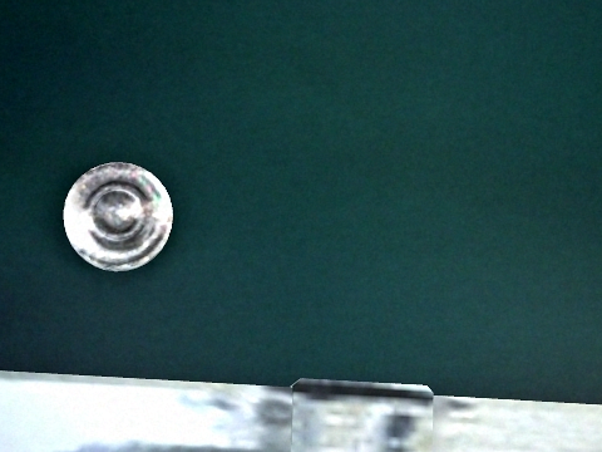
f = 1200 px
Operator: Estimate depth: the round metal disc seen at (117, 205). Reply in plain English.
Robot: It's roughly 388 mm from the lens.
Operator: Estimate depth: point (109, 261). Reply in plain English.
Robot: It's roughly 384 mm from the lens.
Operator: Estimate depth: point (90, 192). Reply in plain English.
Robot: It's roughly 386 mm from the lens.
Operator: Estimate depth: point (143, 219). Reply in plain English.
Robot: It's roughly 387 mm from the lens.
Operator: Estimate depth: point (113, 240). Reply in plain English.
Robot: It's roughly 384 mm from the lens.
Operator: Estimate depth: point (141, 227). Reply in plain English.
Robot: It's roughly 386 mm from the lens.
Operator: Calculate the distance from point (117, 234) to the round metal disc seen at (117, 205). Reply in plain English.
Robot: 10 mm or so.
Operator: distance from camera to point (117, 234)? Reply in plain English.
Robot: Somewhere near 385 mm.
